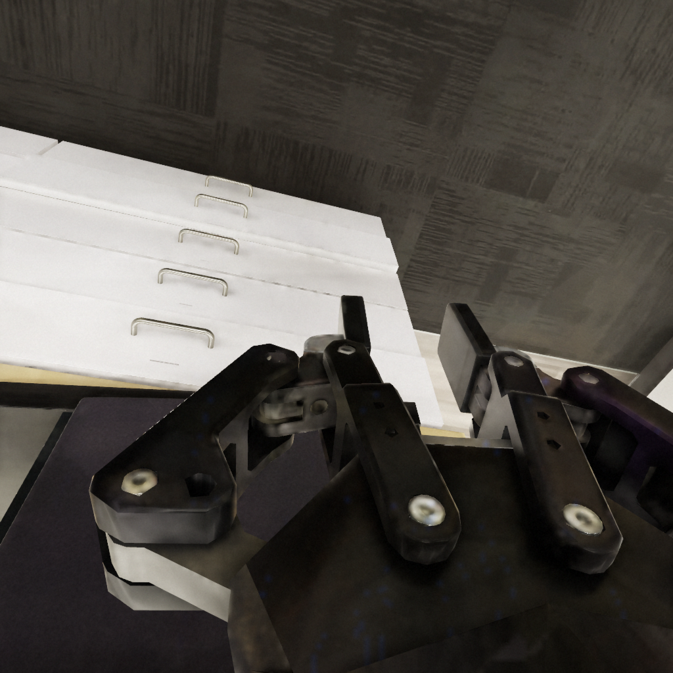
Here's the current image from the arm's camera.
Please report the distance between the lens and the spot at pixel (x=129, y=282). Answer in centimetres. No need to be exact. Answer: It's about 72 cm away.
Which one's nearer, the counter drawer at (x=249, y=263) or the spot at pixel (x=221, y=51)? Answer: The counter drawer at (x=249, y=263) is in front.
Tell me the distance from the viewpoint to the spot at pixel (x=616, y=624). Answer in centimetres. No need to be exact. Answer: I'd say 4 cm.
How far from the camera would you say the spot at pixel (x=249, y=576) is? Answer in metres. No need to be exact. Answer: Close to 0.07 m.
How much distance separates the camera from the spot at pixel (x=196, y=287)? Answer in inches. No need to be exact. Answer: That's 30 in.
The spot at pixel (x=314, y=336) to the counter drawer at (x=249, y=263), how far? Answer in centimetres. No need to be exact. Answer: They're about 75 cm apart.
